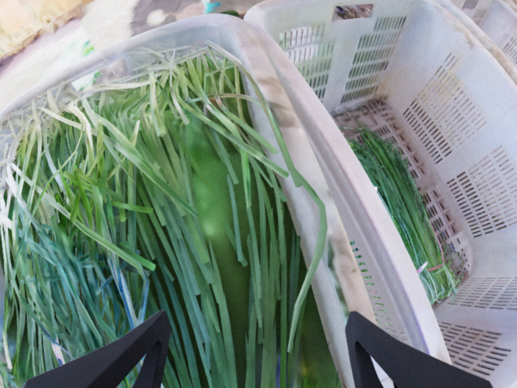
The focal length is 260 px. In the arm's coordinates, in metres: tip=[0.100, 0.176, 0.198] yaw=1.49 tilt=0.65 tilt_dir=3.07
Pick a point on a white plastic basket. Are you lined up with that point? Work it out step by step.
White plastic basket: pixel (363, 215)
Where the gripper would land, going straight down: (258, 303)
Gap right in the picture ≈ 0.097 m
Gap up in the picture ≈ 0.076 m
Picture right, in the arm's axes = (cos(yaw), sin(yaw)) = (cos(1.49), sin(1.49)) = (0.081, 0.997)
Picture up, in the arm's axes = (-sin(yaw), cos(yaw)) = (-0.997, 0.081)
Move = gap right × picture right + gap up × picture up = 0.097 × (0.081, 0.997) + 0.076 × (-0.997, 0.081) = (-0.068, 0.103) m
Target = tip + move = (0.100, 0.176) + (-0.068, 0.103) = (0.032, 0.279) m
Distance to move = √((-0.068)² + 0.103²) = 0.123 m
Lined up (within 0.02 m)? 0.123 ≥ 0.02, so no
